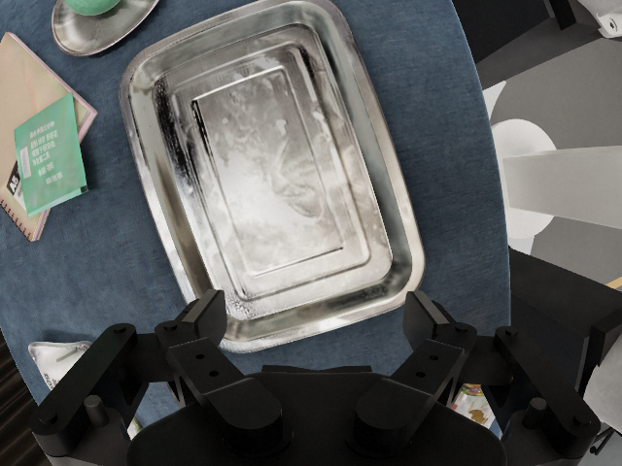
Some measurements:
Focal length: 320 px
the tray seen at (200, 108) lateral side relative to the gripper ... Left.
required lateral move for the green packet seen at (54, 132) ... Left.
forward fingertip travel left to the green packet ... 2.8 in.
